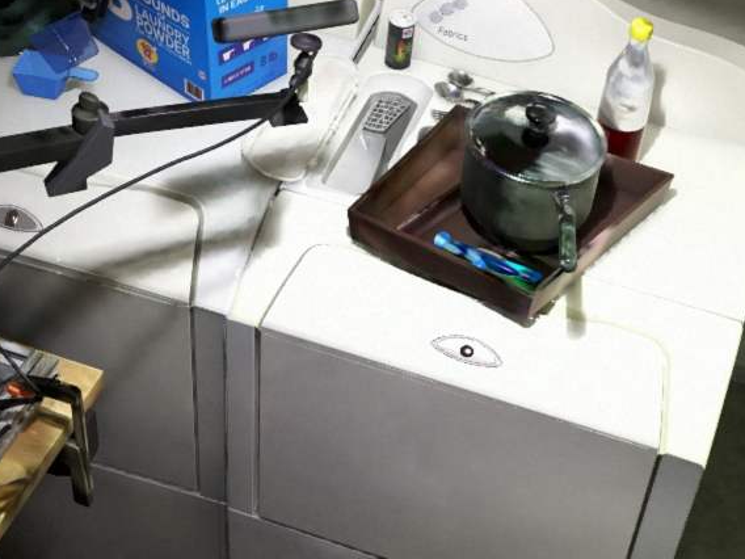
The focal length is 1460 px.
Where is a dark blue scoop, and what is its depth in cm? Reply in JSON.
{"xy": [58, 45], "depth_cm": 208.3}
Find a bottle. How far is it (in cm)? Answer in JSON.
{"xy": [634, 67], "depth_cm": 207.1}
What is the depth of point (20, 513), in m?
2.531
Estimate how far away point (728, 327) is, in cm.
198.2
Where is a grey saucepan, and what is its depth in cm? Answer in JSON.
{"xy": [497, 205], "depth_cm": 196.5}
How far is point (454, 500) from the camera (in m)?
2.134
